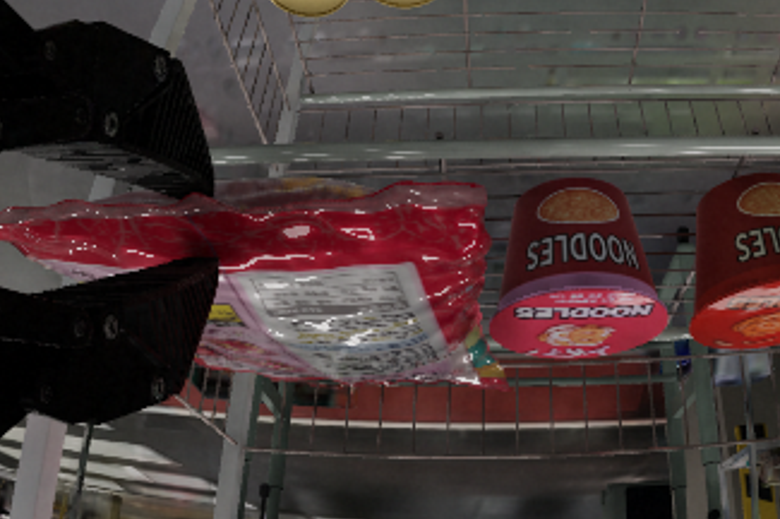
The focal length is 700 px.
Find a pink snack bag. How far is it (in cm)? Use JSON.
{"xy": [390, 313], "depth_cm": 21.6}
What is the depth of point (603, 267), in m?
0.33
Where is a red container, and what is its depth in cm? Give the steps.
Position in the image: (565, 303)
Edges: (504, 267), (647, 267)
Apparent span = 647 - 504 = 143 px
True span ≈ 7.3 cm
Depth = focal length · true span / apparent span = 700 · 7.3 / 143 = 35.7 cm
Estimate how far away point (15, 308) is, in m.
0.10
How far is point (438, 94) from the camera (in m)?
0.70
